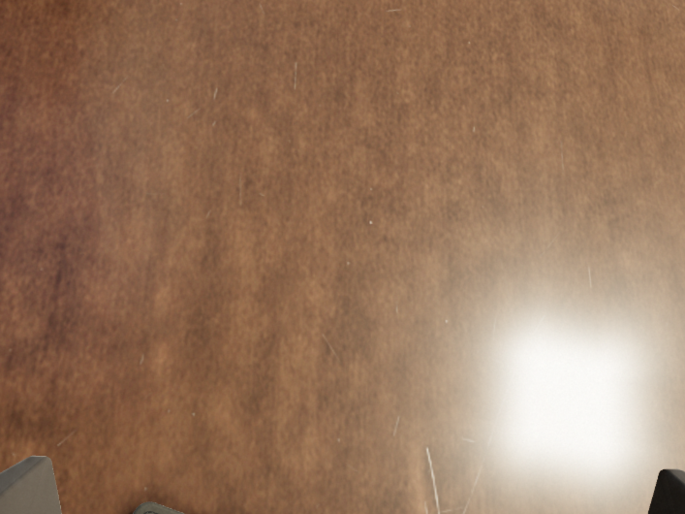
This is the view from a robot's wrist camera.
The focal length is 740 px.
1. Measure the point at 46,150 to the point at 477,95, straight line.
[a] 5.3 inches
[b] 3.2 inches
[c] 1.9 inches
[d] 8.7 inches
d
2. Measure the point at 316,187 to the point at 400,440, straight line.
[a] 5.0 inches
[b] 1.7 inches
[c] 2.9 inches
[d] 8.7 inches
a
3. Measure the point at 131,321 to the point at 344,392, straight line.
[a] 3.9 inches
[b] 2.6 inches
a
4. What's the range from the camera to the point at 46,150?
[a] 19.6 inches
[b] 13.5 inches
b
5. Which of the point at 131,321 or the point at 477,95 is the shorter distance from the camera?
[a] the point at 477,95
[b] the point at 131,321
b
